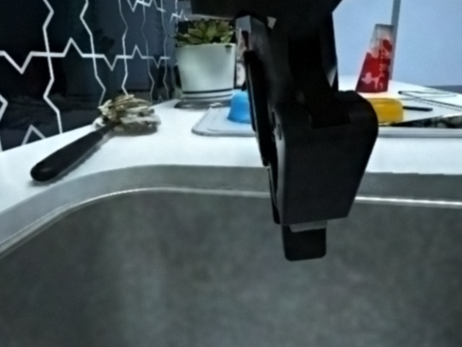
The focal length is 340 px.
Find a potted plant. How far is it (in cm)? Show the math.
Pixel: (199, 83)
Opposite edges: (176, 60), (235, 60)
Size in the image = 235 - 176 = 59 px
Physical size ~ 11.4 cm
Depth = focal length * physical size / size in the image = 340 * 11.4 / 59 = 65.7 cm
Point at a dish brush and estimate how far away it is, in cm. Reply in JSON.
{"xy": [57, 162], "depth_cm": 27.0}
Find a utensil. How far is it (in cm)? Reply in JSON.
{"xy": [431, 123], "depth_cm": 38.4}
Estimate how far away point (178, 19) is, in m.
0.928
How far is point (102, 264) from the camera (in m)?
0.302
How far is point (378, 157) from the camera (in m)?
0.293
